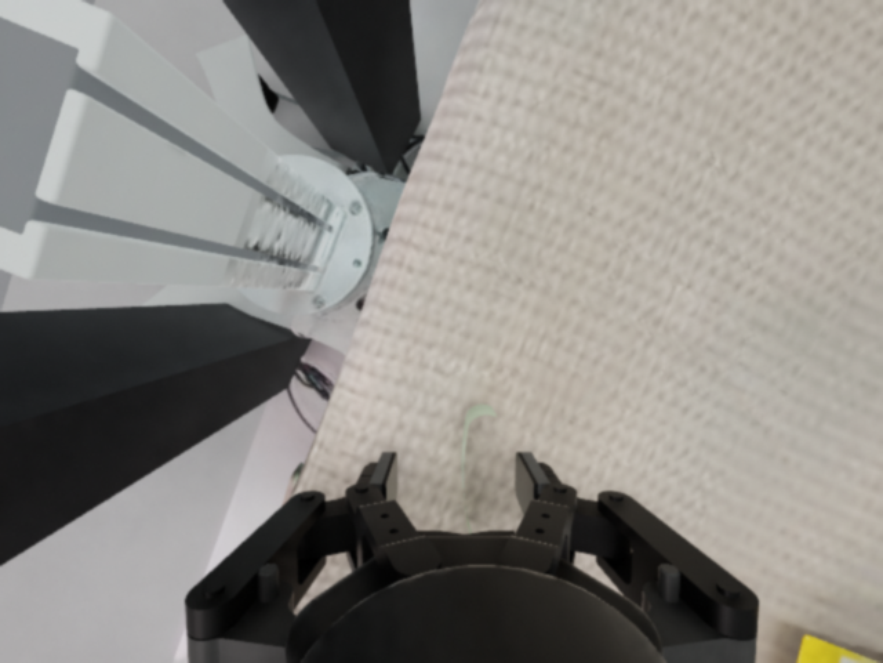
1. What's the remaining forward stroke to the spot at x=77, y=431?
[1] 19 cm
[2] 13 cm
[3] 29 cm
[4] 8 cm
2
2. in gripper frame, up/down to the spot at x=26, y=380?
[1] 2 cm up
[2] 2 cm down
1
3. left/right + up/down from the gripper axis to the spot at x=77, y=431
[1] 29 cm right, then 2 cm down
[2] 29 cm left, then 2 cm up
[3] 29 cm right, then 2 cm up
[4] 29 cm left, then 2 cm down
4
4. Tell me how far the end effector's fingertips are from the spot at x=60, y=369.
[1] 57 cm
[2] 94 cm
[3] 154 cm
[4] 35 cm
4
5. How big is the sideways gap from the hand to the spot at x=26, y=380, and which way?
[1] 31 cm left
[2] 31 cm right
1
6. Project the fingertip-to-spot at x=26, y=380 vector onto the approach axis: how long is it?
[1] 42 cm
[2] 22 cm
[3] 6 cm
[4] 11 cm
4
